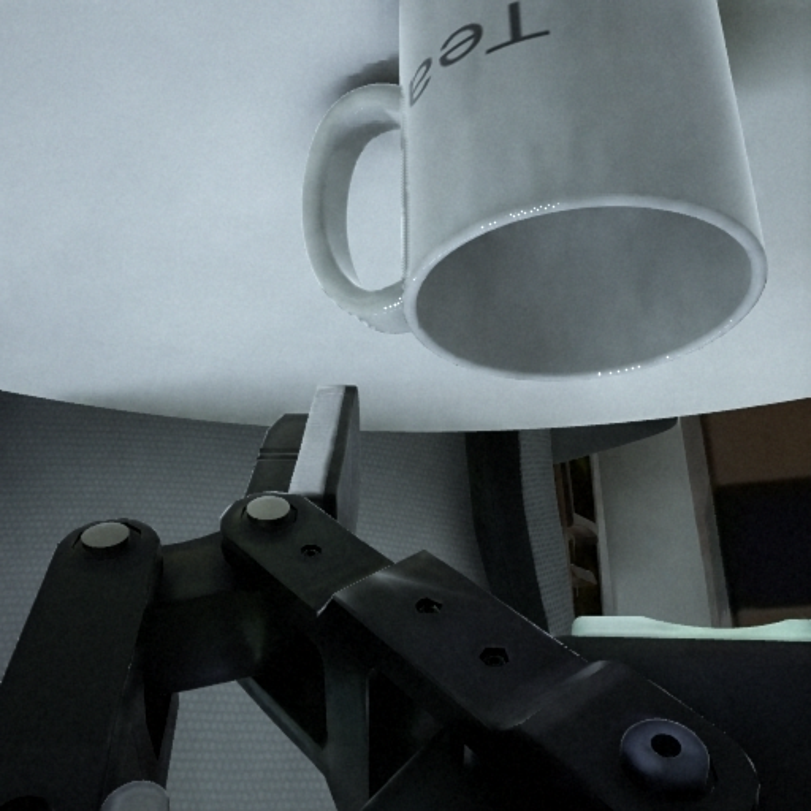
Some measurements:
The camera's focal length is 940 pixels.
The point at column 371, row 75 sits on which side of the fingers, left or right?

left

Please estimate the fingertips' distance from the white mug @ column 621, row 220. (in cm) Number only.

10.9

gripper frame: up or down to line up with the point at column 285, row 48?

up

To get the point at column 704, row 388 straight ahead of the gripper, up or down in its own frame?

down

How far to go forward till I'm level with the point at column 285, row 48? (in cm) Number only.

13.4

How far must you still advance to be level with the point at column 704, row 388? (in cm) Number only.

29.2

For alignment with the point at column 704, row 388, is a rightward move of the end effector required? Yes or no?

yes

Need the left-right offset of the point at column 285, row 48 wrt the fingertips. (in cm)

left by 7.4

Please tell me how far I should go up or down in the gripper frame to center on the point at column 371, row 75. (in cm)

up by 3.8

